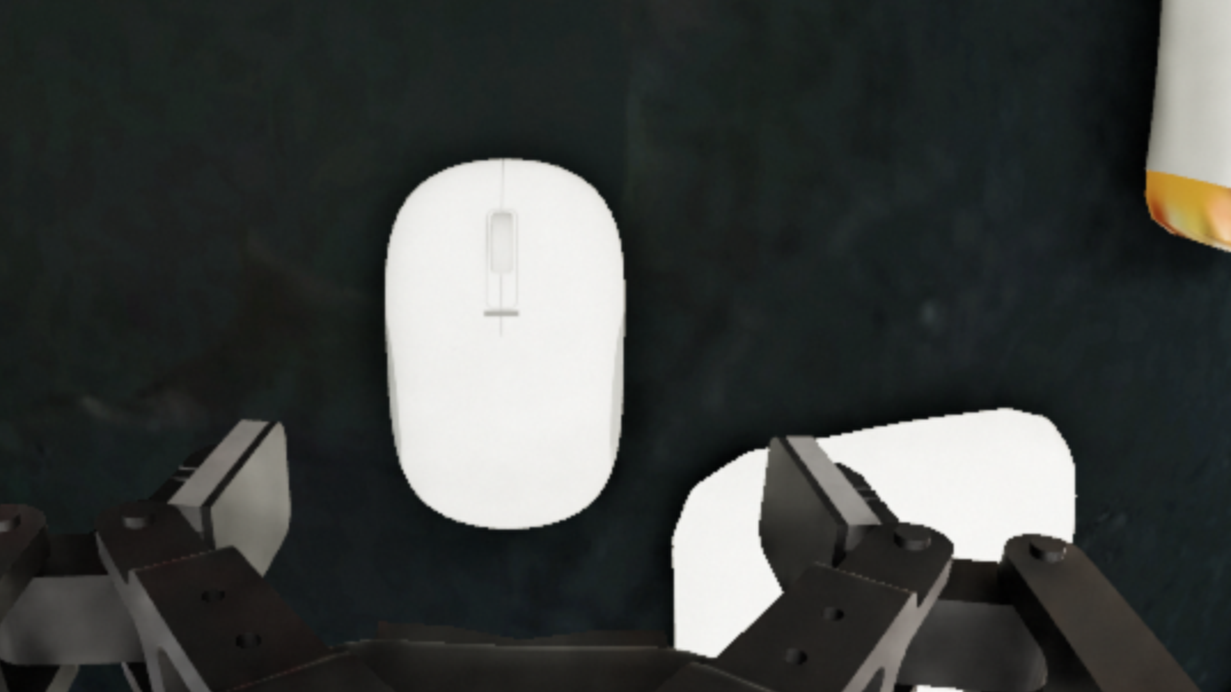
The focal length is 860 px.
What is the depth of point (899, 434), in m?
0.226
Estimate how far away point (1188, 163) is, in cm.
18.6
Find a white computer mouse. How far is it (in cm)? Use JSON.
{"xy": [494, 395], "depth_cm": 19.9}
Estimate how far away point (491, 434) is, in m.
0.202
